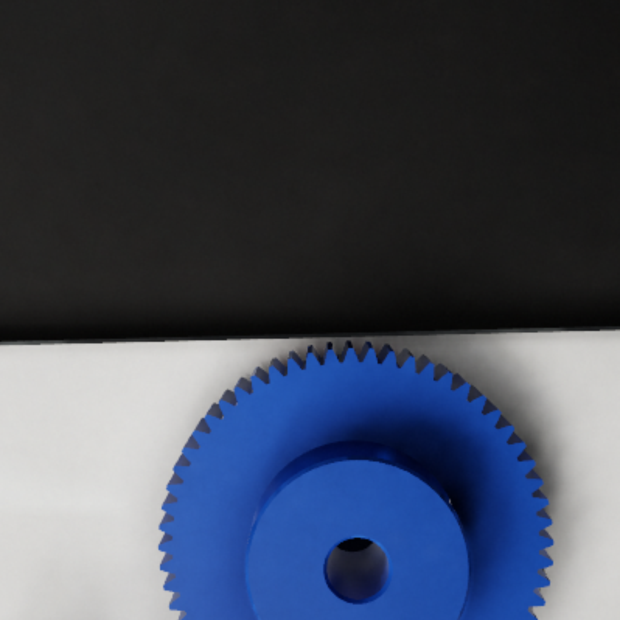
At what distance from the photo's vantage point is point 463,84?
0.155 m

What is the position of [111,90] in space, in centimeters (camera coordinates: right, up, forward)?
(-3.5, 3.8, 15.5)

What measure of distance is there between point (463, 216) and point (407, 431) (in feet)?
0.129

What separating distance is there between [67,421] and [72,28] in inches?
2.69

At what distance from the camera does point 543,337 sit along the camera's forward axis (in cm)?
15.2

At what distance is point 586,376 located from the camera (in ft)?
0.501

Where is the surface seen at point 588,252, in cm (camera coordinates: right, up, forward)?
(4.8, 1.0, 15.7)

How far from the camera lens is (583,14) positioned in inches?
6.05

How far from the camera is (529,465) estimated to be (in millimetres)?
144

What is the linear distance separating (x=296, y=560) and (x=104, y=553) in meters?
0.039

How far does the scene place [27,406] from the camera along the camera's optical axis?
0.504ft

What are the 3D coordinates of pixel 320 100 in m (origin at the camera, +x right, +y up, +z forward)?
(0.002, 0.037, 0.155)

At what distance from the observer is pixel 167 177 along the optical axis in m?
0.156

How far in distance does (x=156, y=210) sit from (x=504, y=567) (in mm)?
82

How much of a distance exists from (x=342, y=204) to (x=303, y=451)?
4.3 centimetres

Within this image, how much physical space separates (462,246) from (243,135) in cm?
4.3

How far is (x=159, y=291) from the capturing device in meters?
0.158

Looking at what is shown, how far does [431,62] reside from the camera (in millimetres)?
155
